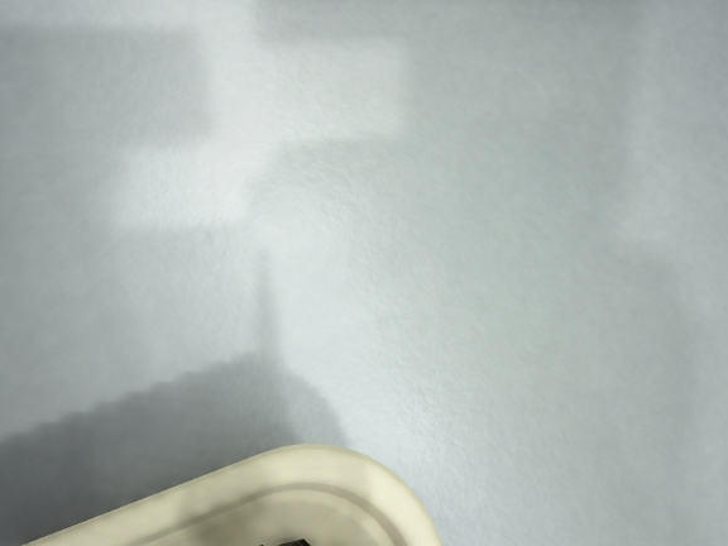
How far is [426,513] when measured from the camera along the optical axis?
147 millimetres

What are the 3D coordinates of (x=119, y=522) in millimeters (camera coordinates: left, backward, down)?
(41, -135, 42)

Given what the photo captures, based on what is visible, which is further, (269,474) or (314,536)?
(314,536)

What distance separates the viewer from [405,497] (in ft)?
0.48

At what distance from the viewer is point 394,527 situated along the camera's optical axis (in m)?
0.15

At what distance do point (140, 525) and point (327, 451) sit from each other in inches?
1.35

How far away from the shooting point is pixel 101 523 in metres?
0.13

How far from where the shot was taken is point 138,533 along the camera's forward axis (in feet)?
0.44

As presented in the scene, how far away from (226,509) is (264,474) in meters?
0.01

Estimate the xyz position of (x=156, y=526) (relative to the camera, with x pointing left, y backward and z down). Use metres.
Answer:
(0.035, -0.136, 0.043)

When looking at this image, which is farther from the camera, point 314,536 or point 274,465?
point 314,536

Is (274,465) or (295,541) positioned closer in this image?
(274,465)

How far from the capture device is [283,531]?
16.4 cm

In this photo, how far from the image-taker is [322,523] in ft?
0.52

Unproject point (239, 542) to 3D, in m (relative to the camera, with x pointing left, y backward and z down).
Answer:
(0.025, -0.162, 0.055)

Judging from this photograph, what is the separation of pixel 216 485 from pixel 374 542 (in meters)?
0.03

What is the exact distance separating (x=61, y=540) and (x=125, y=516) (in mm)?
11

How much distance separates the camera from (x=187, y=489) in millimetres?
139

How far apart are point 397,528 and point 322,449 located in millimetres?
20

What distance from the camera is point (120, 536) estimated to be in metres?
0.13
